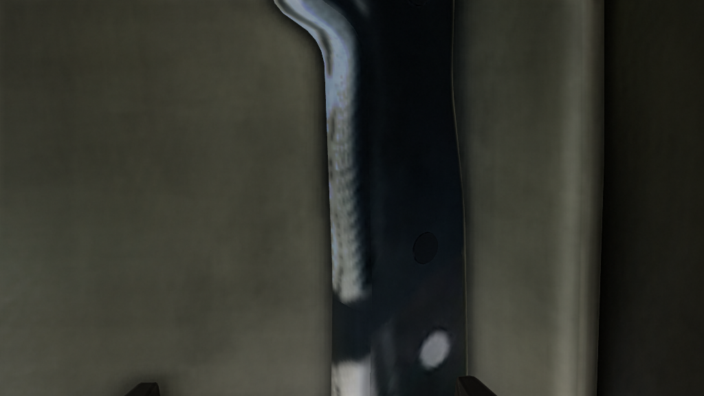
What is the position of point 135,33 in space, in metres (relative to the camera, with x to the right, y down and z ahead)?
(-0.034, -0.026, 0.105)

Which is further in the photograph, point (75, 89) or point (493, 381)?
point (493, 381)

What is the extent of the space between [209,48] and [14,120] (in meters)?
0.032

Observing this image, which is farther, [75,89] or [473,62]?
[473,62]

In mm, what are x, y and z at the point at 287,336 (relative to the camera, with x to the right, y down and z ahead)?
(-12, 27, 130)

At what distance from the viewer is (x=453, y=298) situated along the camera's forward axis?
0.136m

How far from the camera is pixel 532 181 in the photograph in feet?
0.401

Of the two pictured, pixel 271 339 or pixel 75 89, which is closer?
pixel 75 89

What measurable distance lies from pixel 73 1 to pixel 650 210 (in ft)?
0.304

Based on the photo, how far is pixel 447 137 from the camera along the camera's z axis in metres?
0.127

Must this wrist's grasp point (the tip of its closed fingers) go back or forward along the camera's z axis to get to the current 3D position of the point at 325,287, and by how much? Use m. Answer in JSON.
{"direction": "forward", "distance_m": 0.019}

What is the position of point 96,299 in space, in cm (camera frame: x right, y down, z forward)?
(-4.1, 1.6, 10.9)

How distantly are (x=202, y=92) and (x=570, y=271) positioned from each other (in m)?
0.071

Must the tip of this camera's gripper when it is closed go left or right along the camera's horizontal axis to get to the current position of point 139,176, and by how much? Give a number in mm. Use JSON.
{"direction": "left", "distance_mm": 27}

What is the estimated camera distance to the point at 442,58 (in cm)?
12.4

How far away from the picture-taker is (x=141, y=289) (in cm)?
11.3

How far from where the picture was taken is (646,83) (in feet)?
0.336

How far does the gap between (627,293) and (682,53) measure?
41 millimetres

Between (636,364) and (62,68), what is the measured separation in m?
0.103

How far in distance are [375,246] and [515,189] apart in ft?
0.093

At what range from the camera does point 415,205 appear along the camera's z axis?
12.6 centimetres

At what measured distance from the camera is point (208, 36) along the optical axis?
112 mm

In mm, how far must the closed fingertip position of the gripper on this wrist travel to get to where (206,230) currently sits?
35

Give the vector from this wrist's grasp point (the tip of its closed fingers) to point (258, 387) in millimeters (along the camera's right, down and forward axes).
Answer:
(-11, 1, 14)

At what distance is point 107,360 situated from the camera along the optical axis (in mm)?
112
